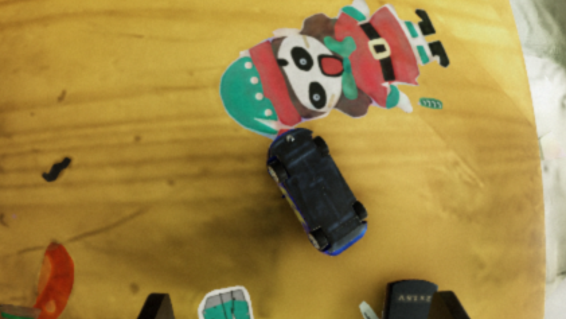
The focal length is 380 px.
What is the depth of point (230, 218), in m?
0.21
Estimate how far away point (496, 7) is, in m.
0.26
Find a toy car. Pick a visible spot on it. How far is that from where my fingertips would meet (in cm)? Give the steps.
Where the fingertips would meet: pixel (301, 296), depth ≈ 13.1 cm
Toy car: pixel (303, 179), depth ≈ 19.8 cm
Forward = object depth - fingertip depth = 19.8 - 13.1 = 6.7 cm
Right of the fingertips ≈ 0.3 cm
Down from the fingertips ≈ -4.5 cm
Total distance = √(forward² + right² + down²) = √(6.7² + 0.3² + (-4.5)²) = 8.1 cm
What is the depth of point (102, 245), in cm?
19.8
